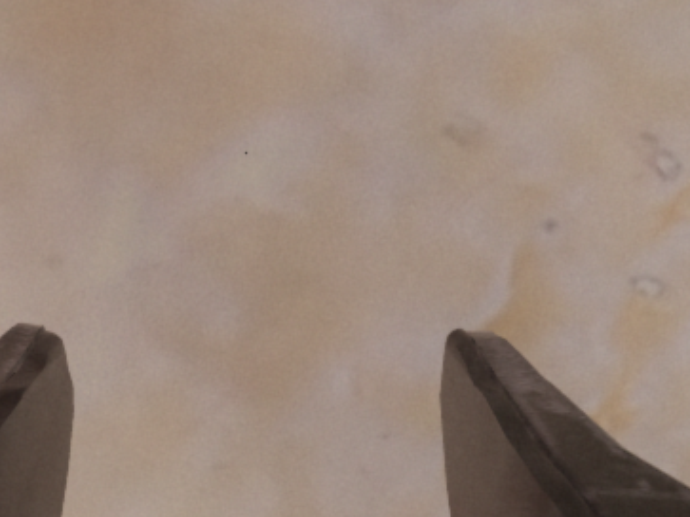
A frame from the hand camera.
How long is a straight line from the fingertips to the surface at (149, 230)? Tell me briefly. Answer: That's about 4.9 inches.
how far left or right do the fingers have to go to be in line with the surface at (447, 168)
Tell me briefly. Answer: Roughly 1.4 inches right for the surface at (447, 168).
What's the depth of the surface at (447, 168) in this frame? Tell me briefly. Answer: It's about 10.4 inches away.
